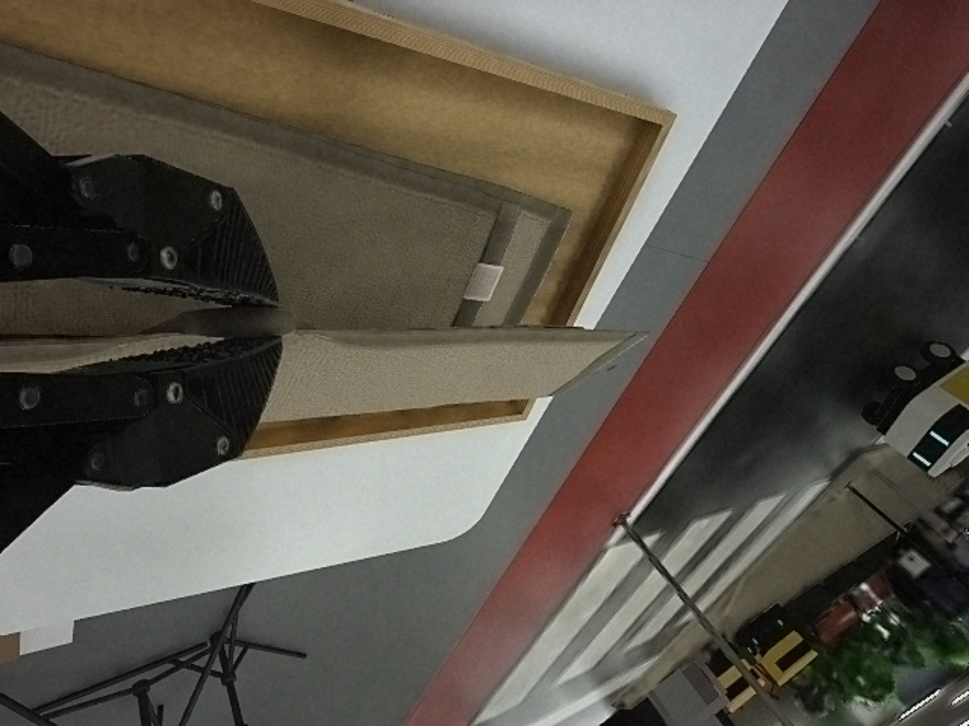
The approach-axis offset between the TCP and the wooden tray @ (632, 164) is 208 mm.
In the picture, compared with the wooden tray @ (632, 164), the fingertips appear lower.
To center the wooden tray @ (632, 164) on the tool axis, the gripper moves 155 mm to the right and 103 mm up.
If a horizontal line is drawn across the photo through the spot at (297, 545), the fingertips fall above it.
